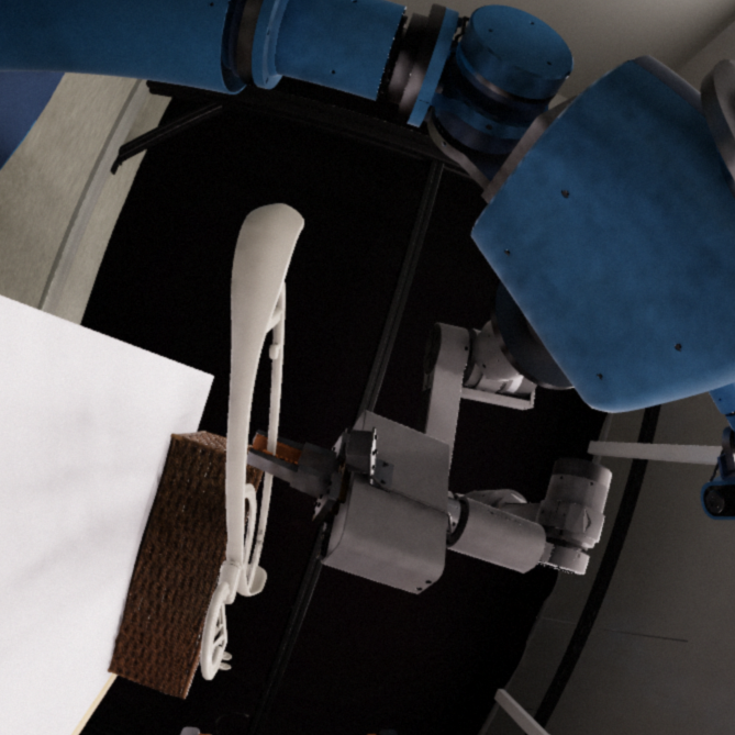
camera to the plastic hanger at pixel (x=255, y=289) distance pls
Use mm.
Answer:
246
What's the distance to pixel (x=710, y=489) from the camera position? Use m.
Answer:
0.449
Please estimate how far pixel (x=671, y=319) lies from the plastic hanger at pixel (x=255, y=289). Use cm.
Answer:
29.4
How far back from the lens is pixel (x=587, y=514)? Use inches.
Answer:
16.5
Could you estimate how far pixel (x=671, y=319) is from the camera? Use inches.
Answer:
13.0
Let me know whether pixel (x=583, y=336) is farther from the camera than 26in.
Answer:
no
